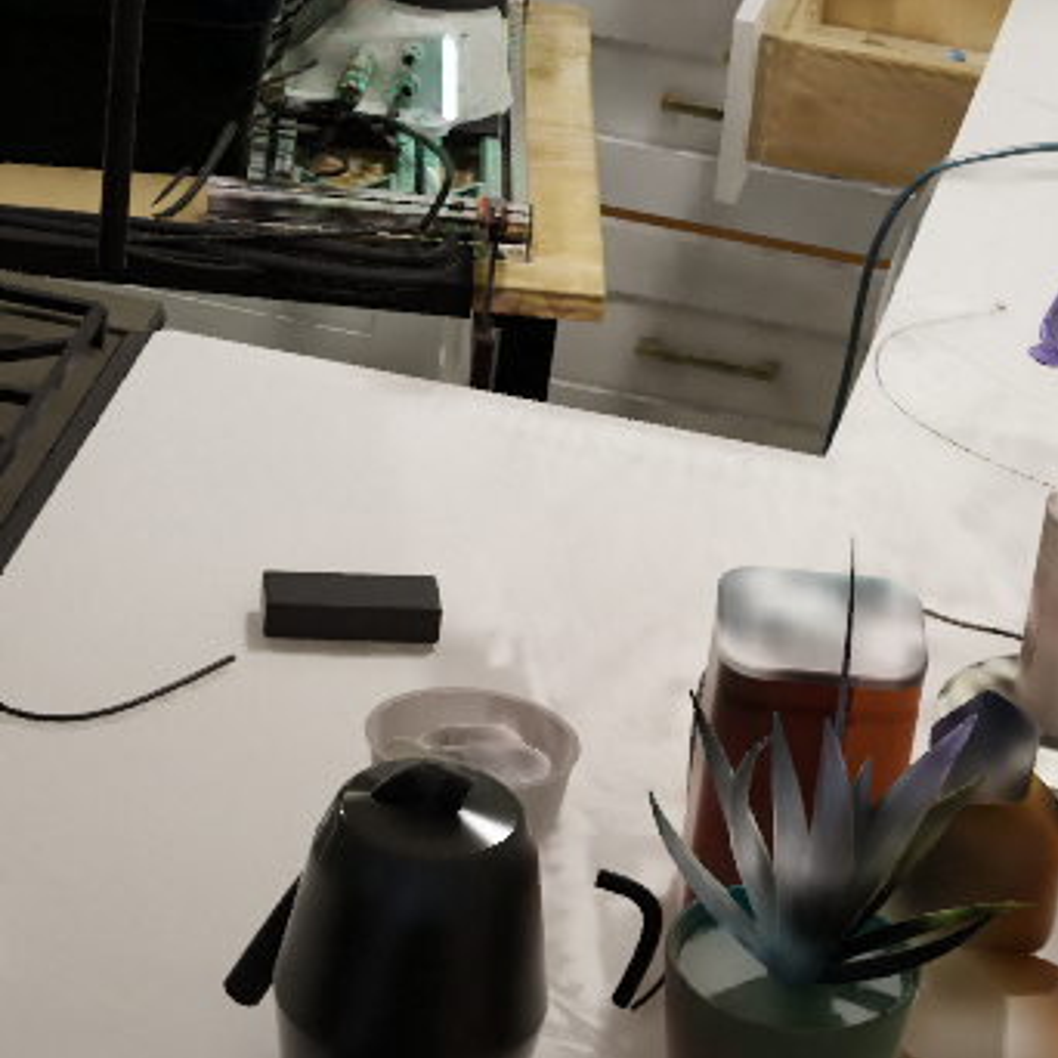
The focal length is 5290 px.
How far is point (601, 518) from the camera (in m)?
3.779
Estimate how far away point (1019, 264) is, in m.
4.210
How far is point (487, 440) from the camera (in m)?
3.856
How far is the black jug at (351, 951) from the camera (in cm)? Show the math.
True size ~ 19.0 cm
Opposite edges: (238, 960), (544, 937)
Size in pixels = sqrt((544 - 238)**2 + (960 - 937)**2) = 307 px
Distance from the camera = focal length * true size / size in pixels = 5290 * 19.0 / 307 = 327.4 cm
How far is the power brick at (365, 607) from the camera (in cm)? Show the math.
True size ~ 12.3 cm
Opposite edges: (259, 604), (442, 610)
Size in pixels = sqrt((442 - 259)**2 + (610 - 604)**2) = 183 px
Distance from the camera = focal length * true size / size in pixels = 5290 * 12.3 / 183 = 355.6 cm
